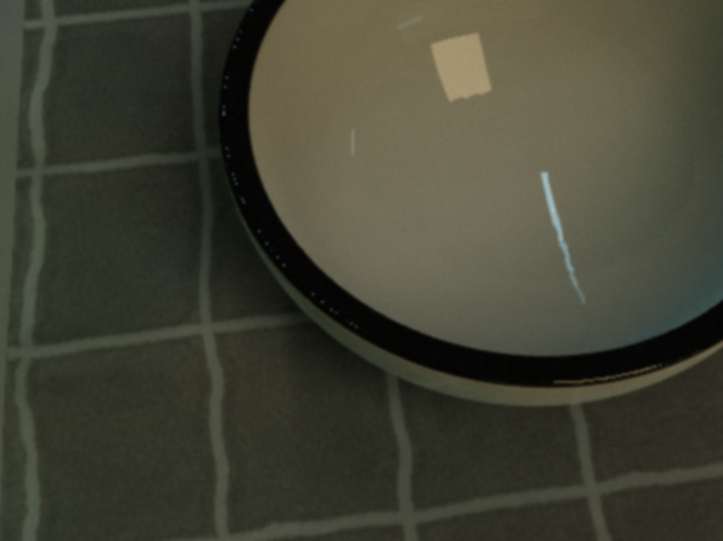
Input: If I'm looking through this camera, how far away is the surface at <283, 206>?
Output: Looks like 6.9 inches.
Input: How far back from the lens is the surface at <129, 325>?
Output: Roughly 7.9 inches.
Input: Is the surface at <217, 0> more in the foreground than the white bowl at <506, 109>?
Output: nope
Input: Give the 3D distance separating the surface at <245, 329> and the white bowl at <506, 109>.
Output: 3.2 inches or so.
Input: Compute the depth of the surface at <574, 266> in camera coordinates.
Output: Somewhere near 7.6 inches.
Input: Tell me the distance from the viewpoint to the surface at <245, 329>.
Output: It's 7.9 inches away.
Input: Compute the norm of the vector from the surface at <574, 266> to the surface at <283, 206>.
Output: 2.6 inches
